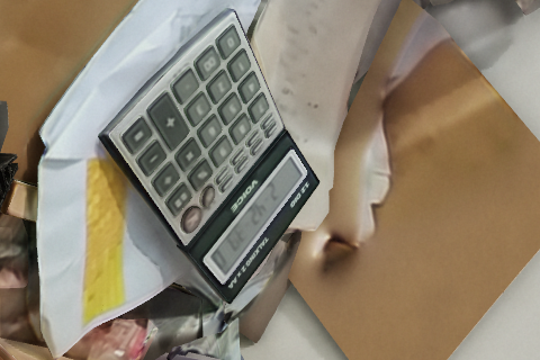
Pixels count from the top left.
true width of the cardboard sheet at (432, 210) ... 18.5 centimeters
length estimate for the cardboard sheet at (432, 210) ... 26.3 centimeters
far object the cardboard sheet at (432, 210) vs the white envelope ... the cardboard sheet
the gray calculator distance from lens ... 38.6 centimeters
